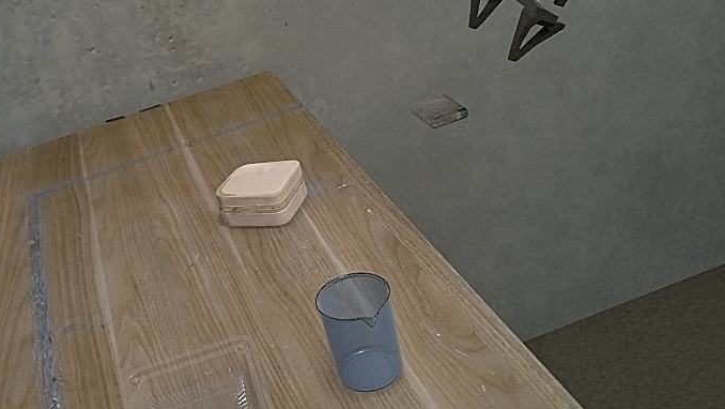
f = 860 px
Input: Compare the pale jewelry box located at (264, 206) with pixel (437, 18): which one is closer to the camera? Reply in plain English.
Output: It's the pale jewelry box located at (264, 206).
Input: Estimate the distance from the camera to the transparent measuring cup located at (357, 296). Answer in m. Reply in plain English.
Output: Estimated at 0.87 metres.
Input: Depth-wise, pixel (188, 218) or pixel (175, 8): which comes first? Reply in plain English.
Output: Pretty sure it's pixel (188, 218).
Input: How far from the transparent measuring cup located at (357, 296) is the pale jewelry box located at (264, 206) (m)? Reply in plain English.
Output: Somewhere around 0.31 metres.
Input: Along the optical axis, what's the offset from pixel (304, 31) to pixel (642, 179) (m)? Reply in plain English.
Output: Pixel (642, 179) sits 0.44 metres further back.
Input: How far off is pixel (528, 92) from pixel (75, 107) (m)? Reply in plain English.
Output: Roughly 0.96 metres.
